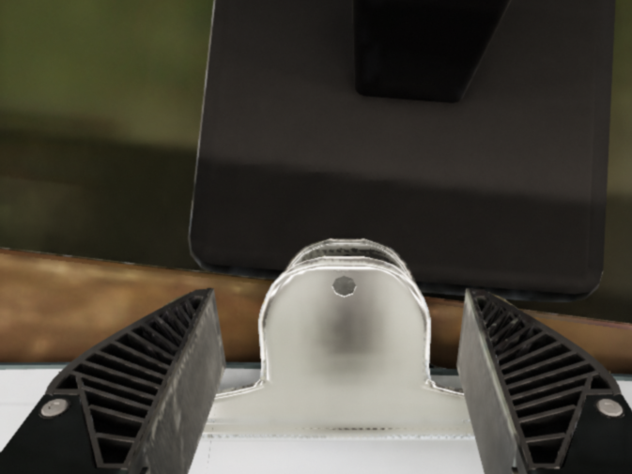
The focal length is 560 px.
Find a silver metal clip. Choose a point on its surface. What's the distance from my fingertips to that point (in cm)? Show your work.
Where the fingertips would meet: at (341, 313), depth ≈ 16.0 cm
Silver metal clip: at (331, 333), depth ≈ 16.1 cm
Ahead = object depth − fingertip depth = 16.1 − 16.0 = 0.1 cm
Right of the fingertips ≈ -0.3 cm
Down from the fingertips ≈ 0.6 cm
Total distance = √(ahead² + right² + down²) = √(0.1² + (-0.3)² + 0.6²) = 0.7 cm
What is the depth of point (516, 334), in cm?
12.8
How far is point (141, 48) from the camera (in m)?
1.03
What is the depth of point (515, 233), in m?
0.74
